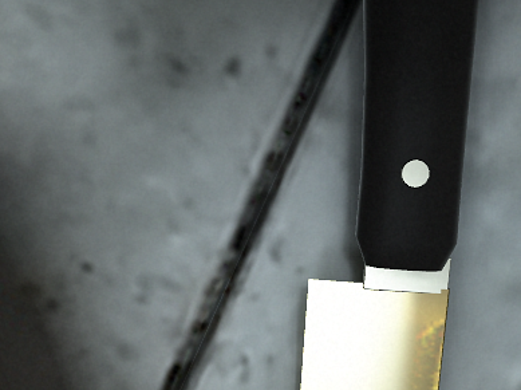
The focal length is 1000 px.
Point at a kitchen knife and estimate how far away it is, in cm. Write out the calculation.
Position in the image: (377, 345)
Opposite edges: (308, 289), (448, 305)
Apparent size = sqrt((448 - 308)^2 + (305 - 289)^2) = 141 px
Real size: about 2.2 cm
Distance from the camera = focal length * real size / apparent size = 1000 * 2.2 / 141 = 15.6 cm
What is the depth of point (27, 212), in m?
0.159
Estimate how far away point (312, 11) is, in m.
0.153
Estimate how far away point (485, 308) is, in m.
0.162
